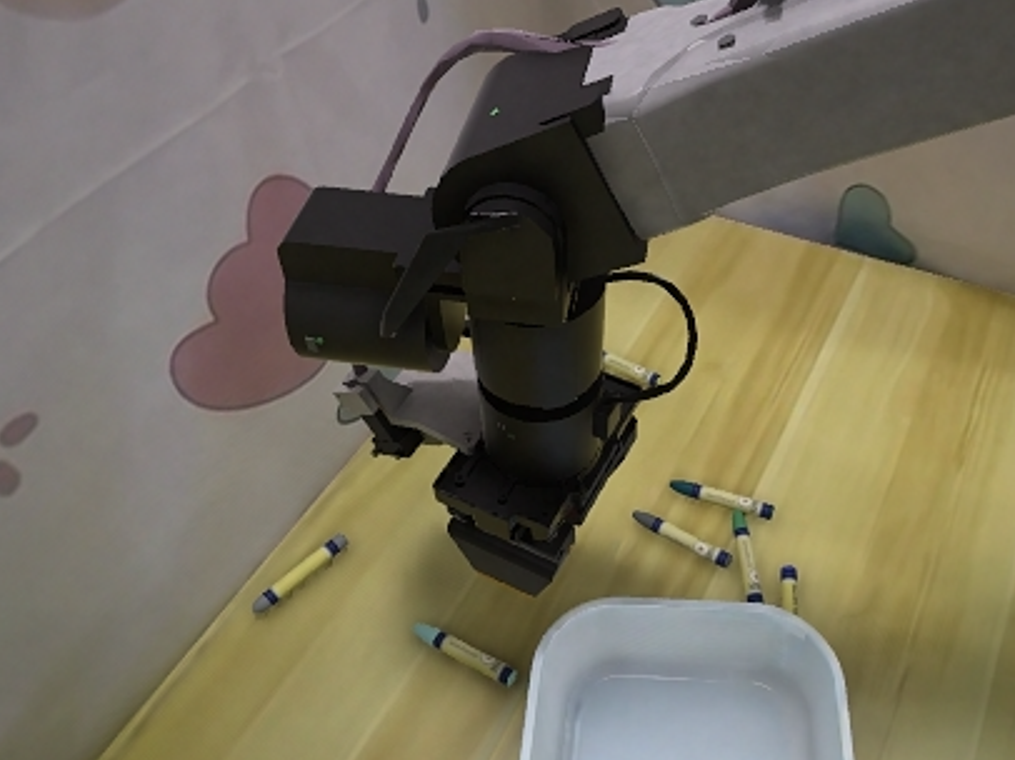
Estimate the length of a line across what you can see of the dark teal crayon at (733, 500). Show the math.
Real span: about 7.1 cm
Edges: (670, 483), (772, 512)
Span in pixels = sqrt((772 - 670)^2 + (512 - 483)^2) = 106 px
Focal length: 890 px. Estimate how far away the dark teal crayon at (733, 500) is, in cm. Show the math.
Distance from the camera = focal length * real span / span in pixels = 890 * 7.1 / 106 = 59.6 cm
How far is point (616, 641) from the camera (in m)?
0.516
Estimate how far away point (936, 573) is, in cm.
56.2
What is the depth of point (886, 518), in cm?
59.1
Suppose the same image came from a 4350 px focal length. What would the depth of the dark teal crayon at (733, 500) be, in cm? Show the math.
Distance from the camera = focal length * real span / span in pixels = 4350 * 7.1 / 106 = 291.4 cm
